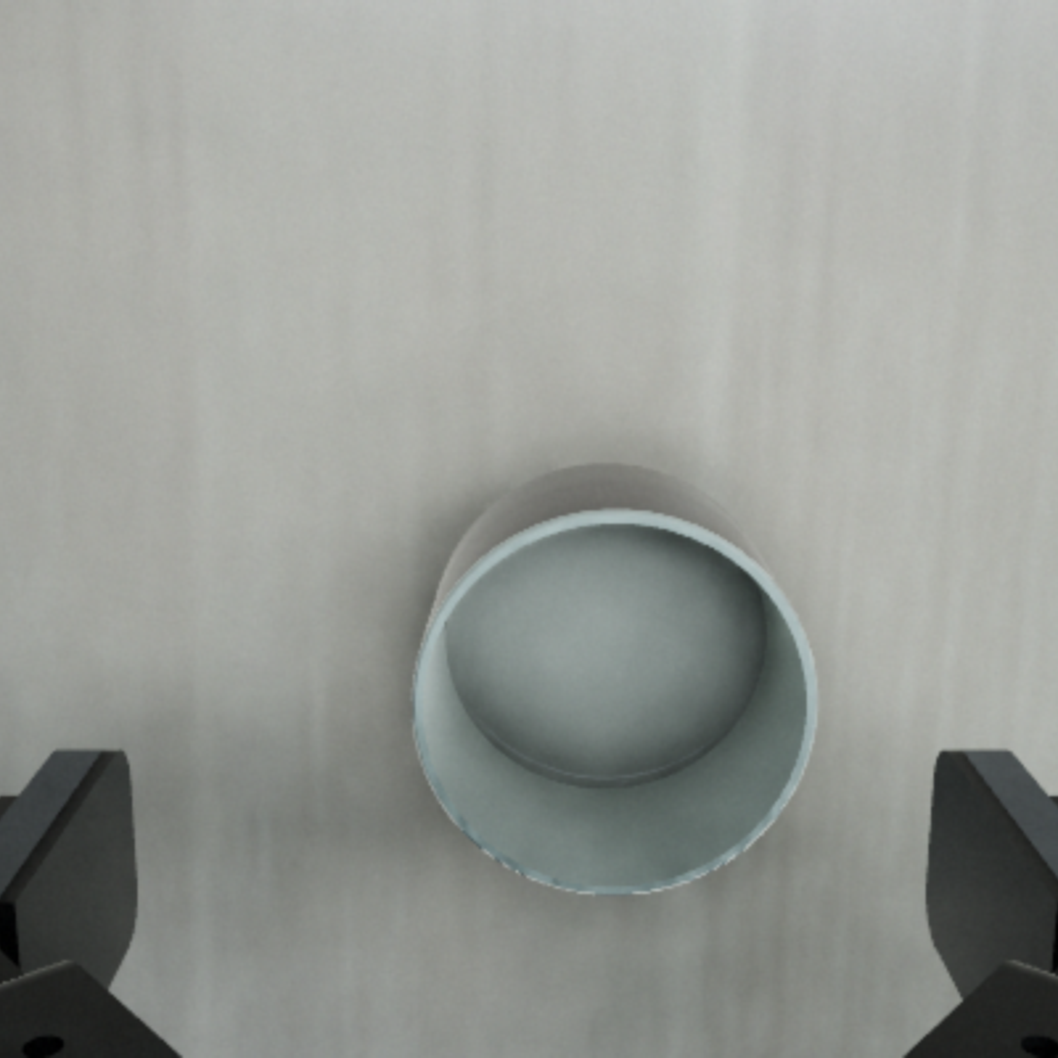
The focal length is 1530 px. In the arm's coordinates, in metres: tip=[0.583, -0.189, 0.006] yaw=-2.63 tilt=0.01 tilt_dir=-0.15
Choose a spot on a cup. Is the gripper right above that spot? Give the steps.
Cup: pixel (686, 726)
Going straight down, the gripper lands at: (529, 597)
Gap right in the picture ≈ 0.027 m
Gap up in the picture ≈ -0.022 m
Picture right, in the arm's axes = (cos(yaw), sin(yaw)) = (cos(-2.63), sin(-2.63)) = (-0.872, -0.490)
Picture up, in the arm's axes = (-sin(yaw), cos(yaw)) = (0.490, -0.872)
Move = gap right * picture right + gap up * picture up = 0.027 * (-0.872, -0.490) + (-0.022) * (0.490, -0.872) = (-0.034, 0.006) m
Goal = tip + move = (0.583, -0.189) + (-0.034, 0.006) = (0.549, -0.183) m
Distance to move = sqrt((-0.034)^2 + 0.006^2) = 0.035 m
Lined up (within 0.02 m)? 0.035 >= 0.02, so no
